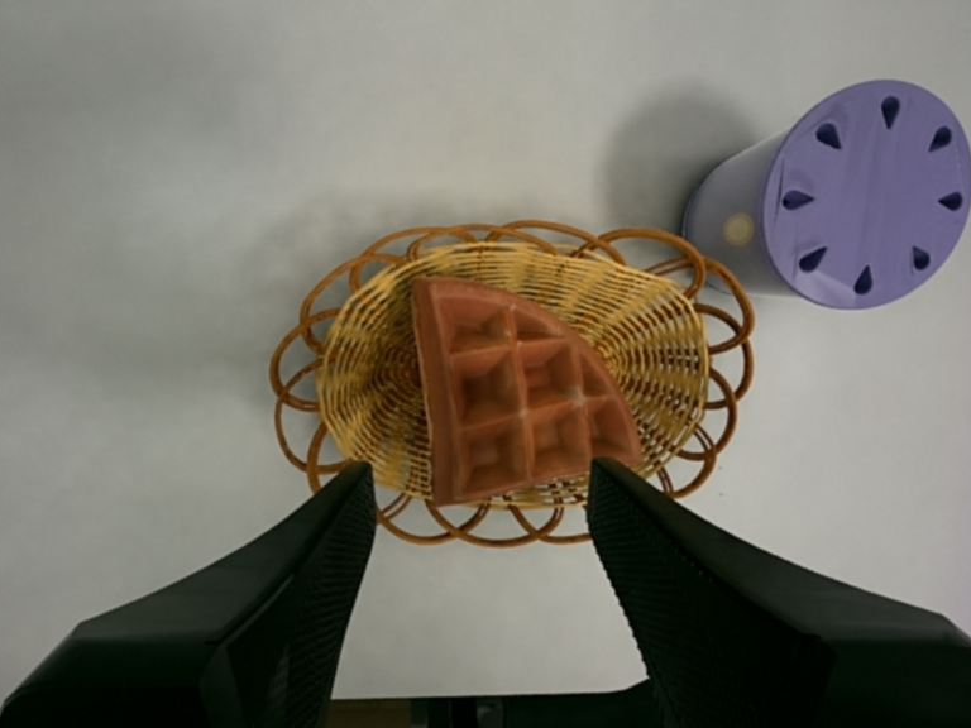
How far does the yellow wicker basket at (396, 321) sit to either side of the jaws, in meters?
left: 0.033m
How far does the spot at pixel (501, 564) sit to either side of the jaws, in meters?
right: 0.016m
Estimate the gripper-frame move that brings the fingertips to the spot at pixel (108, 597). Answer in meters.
left: 0.180m, then down: 0.104m, then forward: 0.054m
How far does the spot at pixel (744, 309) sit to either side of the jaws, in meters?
right: 0.098m
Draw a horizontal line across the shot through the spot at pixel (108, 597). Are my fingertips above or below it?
above
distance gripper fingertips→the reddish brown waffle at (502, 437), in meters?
~0.033m
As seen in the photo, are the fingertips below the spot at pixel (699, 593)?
no
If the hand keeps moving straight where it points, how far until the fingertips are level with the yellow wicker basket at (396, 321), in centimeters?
~7.1cm
